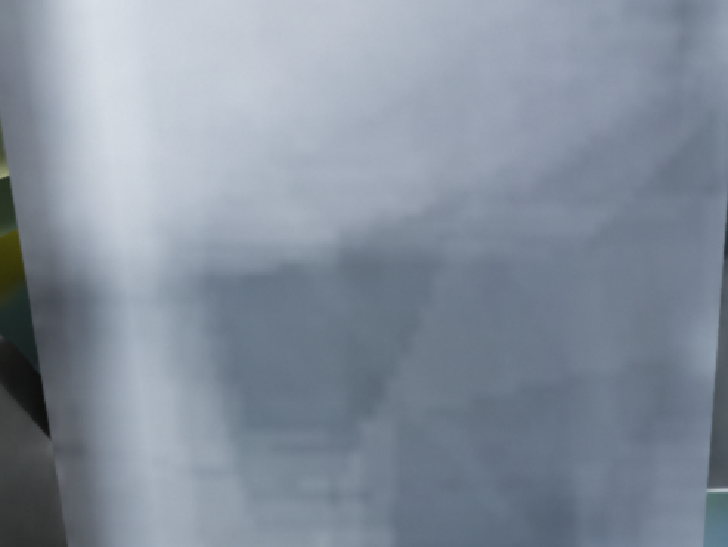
I'd like to know the distance between the point at 117,192 and the point at 353,340.
(A) 5.2 centimeters
(B) 3.4 centimeters
(C) 2.2 centimeters
(D) 7.9 centimeters
(C) 2.2 centimeters

Is the point at 353,340 more distant from the camera than 20 centimeters?
(A) No
(B) Yes
(A) No

Tell me the distance from the viewpoint to the point at 214,277.
(A) 15.6 centimeters
(B) 3.9 centimeters
(C) 31.4 centimeters
(D) 7.8 centimeters
(D) 7.8 centimeters

distance from camera to the point at 296,358?
(A) 5.4 centimeters
(B) 7.9 centimeters
(B) 7.9 centimeters

From where this photo was taken, how far away is the point at 117,192?
(A) 7.6 centimeters
(B) 3.7 centimeters
(A) 7.6 centimeters

I want to know how far the point at 470,411 is from the camera.
(A) 4.5 centimeters
(B) 8.0 centimeters
(B) 8.0 centimeters

does the point at 510,67 sit further than 20 centimeters away from the lens
(A) Yes
(B) No
(B) No

